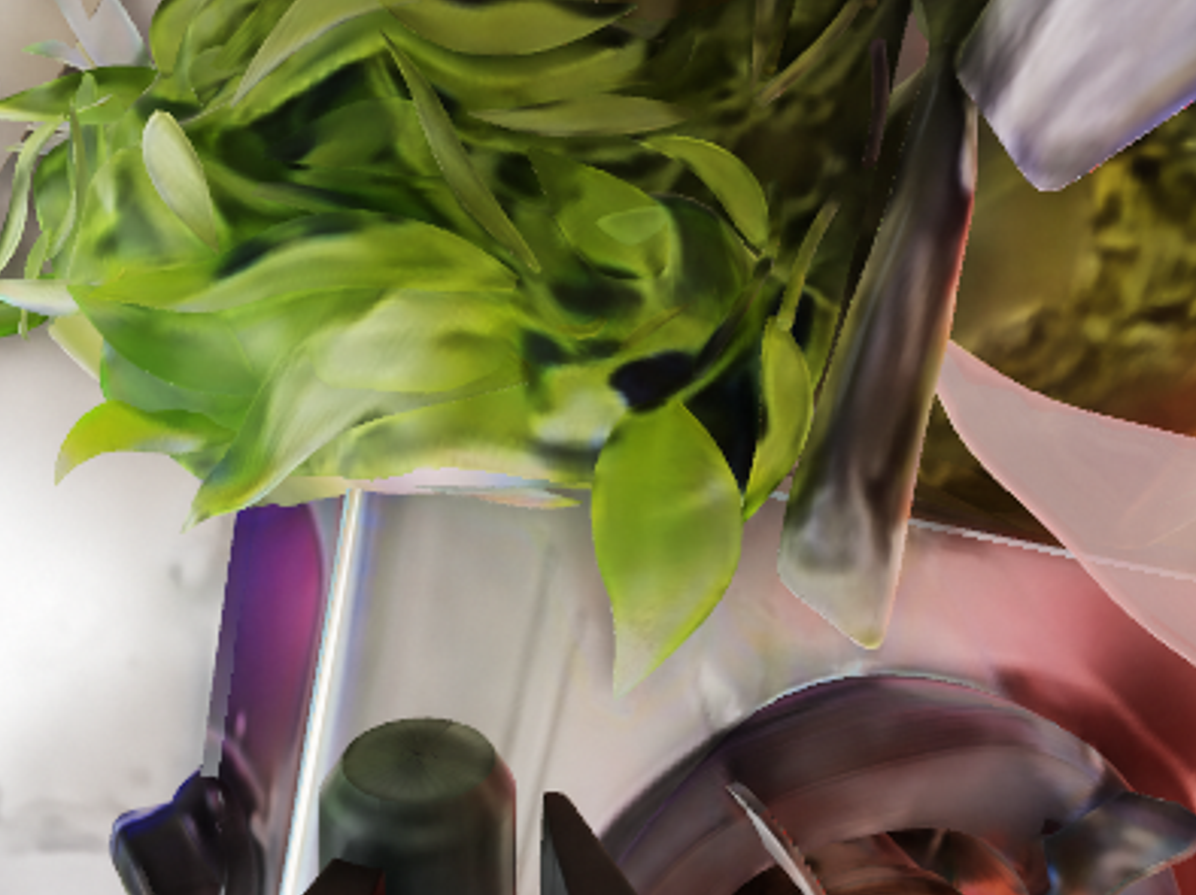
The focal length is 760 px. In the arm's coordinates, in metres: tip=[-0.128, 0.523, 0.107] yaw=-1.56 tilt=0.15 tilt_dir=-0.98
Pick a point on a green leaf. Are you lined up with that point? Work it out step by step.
Green leaf: at (292, 395)
Spot straight below the gripper: (442, 591)
Gap right in the image: about -0.032 m
Gap up in the image: about 0.050 m
Image right, in the arm's axes = (cos(yaw), sin(yaw)) = (cos(-1.56), sin(-1.56)) = (0.011, -1.000)
Image up, in the arm's axes = (-sin(yaw), cos(yaw)) = (1.000, 0.011)
Move = gap right * image right + gap up * image up = -0.032 * (0.011, -1.000) + 0.050 * (1.000, 0.011) = (0.050, 0.033) m
Goal = tip + move = (-0.128, 0.523) + (0.050, 0.033) = (-0.078, 0.556) m
Distance to move = sqrt(0.050^2 + 0.033^2) = 0.060 m
Lined up (within 0.02 m)? 0.060 >= 0.02, so no
